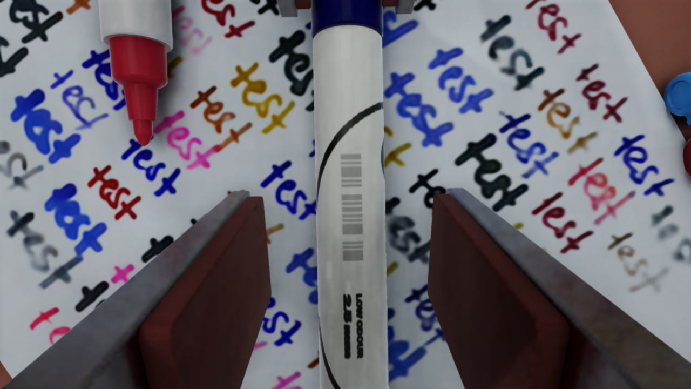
Relative to the gripper, how far over to the left or right is the point at (452, 148)?
right 3.1cm
How far away from the fingertips is the white marker at (354, 46)?
~4.2cm
If the end effector travels 2cm straight along where it's pointed, does it stop short of the point at (500, 154)? (Y/N)
Y
